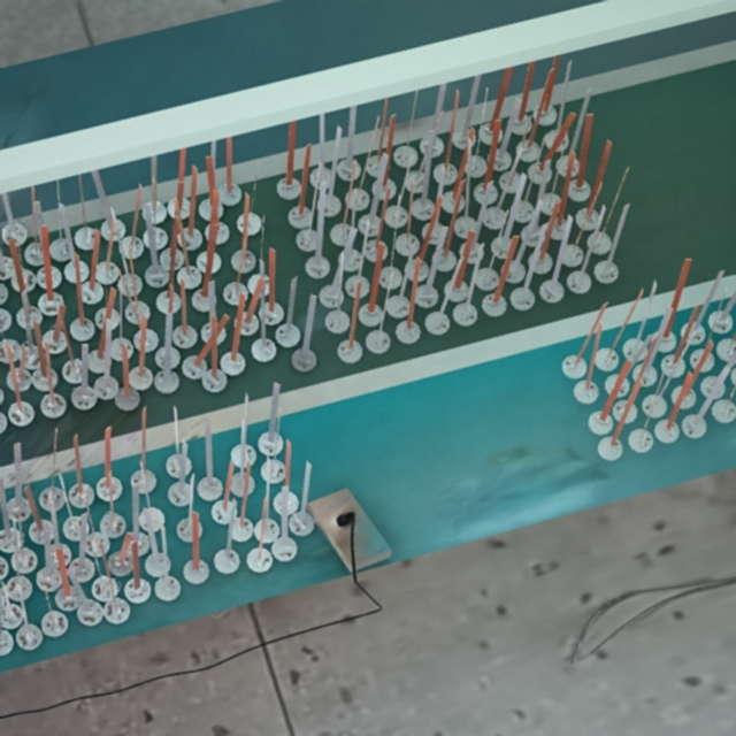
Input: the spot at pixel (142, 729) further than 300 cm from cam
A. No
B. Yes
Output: B
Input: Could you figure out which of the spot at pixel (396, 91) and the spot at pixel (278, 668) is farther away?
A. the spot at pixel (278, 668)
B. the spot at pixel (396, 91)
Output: A
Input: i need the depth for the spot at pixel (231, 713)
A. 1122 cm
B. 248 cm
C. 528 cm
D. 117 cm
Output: C
